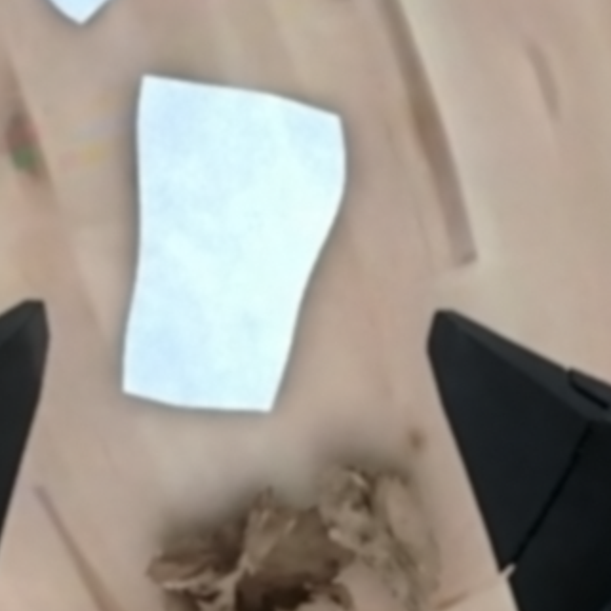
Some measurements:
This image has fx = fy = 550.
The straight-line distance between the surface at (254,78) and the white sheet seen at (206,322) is 0.08 metres.
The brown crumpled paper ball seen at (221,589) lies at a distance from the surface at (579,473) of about 0.13 metres.
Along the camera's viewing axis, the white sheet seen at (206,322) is 0.17 metres out.
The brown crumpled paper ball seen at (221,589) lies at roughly 0.16 metres from the camera.
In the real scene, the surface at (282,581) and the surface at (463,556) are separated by 0.08 metres, point to point.
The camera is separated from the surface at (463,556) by 0.22 metres.
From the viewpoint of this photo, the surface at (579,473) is 0.07 metres away.
